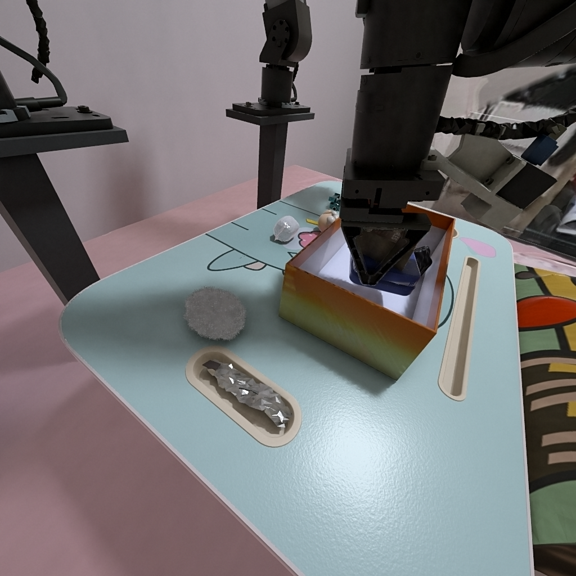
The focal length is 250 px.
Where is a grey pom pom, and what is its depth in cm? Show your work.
Pixel: (219, 320)
Opposite edges: (184, 306), (244, 321)
Apparent size = √((244 − 184)² + (321 − 306)²) = 62 px
Real size ≈ 5.4 cm
Depth = focal length × real size ÷ apparent size = 250 × 5.4 ÷ 62 = 21.8 cm
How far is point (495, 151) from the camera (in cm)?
17.7
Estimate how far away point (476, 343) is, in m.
0.262
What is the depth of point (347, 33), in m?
1.255
